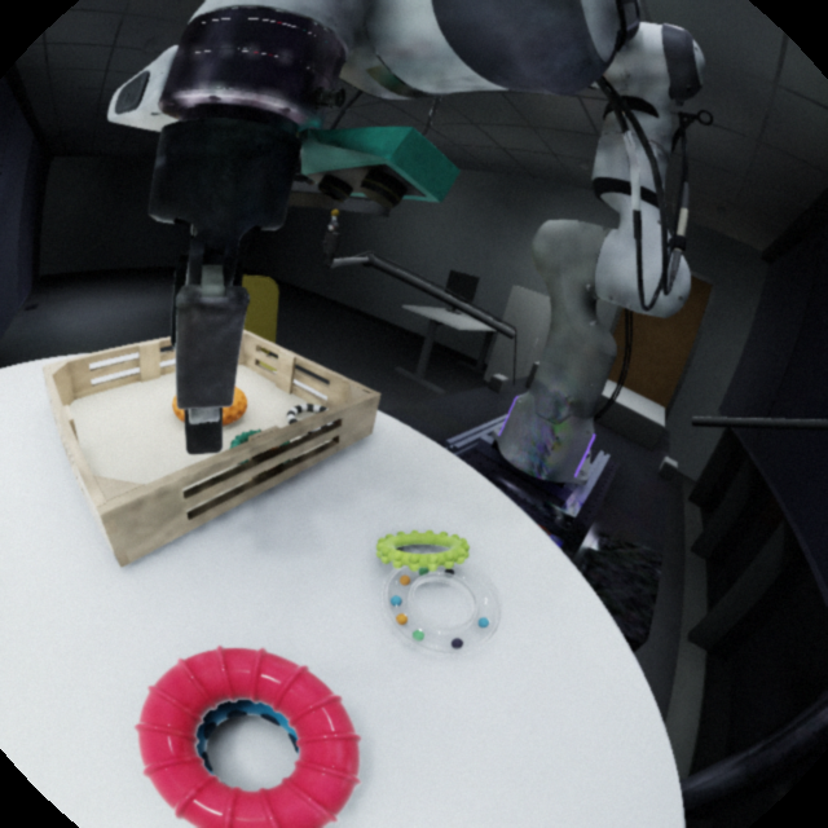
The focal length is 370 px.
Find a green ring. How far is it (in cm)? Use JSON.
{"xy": [390, 550], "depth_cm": 23.8}
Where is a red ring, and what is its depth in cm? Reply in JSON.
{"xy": [321, 712], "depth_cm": 10.9}
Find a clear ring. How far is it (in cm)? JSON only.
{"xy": [423, 628], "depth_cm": 19.2}
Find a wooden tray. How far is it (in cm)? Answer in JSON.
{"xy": [130, 424], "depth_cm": 30.8}
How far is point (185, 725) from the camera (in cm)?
8.6
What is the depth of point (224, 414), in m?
0.346
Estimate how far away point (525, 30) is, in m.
0.083
